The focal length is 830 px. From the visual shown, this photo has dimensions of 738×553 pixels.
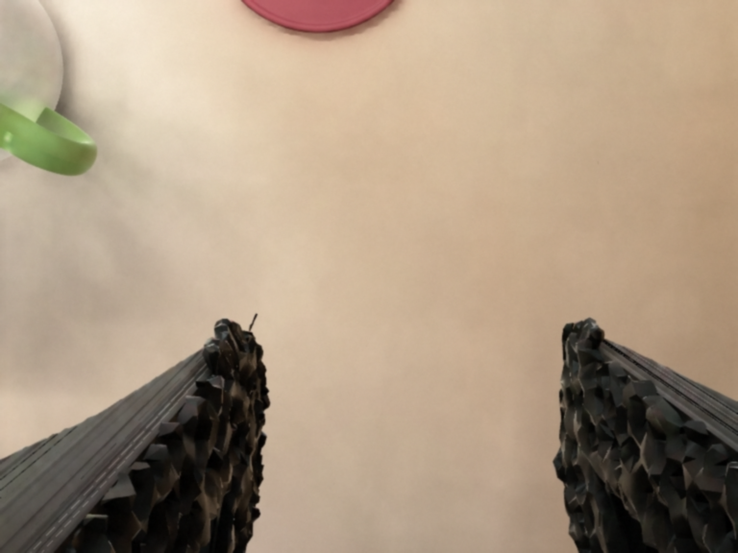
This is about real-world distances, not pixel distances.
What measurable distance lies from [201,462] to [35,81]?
0.269 meters

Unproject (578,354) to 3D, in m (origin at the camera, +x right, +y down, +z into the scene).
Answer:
(0.024, 0.009, 0.094)

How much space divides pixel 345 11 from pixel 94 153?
0.118 meters

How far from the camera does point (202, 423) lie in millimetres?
74

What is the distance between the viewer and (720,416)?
2.68 inches

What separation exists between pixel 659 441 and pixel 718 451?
1.1cm

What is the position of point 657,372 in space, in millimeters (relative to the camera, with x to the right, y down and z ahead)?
(29, 10, 82)

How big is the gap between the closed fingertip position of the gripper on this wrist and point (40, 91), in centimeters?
25.7

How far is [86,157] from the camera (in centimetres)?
29.3

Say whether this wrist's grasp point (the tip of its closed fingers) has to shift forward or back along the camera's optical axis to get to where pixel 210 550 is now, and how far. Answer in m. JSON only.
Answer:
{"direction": "back", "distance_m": 0.022}

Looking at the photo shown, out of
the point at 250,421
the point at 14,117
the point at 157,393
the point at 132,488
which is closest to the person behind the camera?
the point at 132,488

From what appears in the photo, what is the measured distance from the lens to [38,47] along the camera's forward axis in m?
0.303

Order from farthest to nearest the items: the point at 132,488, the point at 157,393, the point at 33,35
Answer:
the point at 33,35 > the point at 157,393 > the point at 132,488

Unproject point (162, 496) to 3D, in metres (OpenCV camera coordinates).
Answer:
(-0.015, 0.016, 0.060)

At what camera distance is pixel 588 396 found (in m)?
0.091

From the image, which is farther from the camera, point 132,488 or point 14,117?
point 14,117

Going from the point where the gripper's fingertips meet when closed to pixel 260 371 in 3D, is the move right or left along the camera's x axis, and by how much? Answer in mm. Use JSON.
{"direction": "left", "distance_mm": 18}

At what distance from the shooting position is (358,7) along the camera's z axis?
340mm

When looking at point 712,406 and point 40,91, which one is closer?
point 712,406

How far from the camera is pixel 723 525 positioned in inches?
2.37

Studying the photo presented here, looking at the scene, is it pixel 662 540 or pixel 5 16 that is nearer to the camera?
pixel 662 540

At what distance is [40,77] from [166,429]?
27.9 cm

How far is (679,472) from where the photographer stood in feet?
0.225

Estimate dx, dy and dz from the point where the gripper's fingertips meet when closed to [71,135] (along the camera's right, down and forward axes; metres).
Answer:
(-0.119, -0.067, 0.211)

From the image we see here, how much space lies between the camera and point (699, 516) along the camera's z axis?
0.064 m
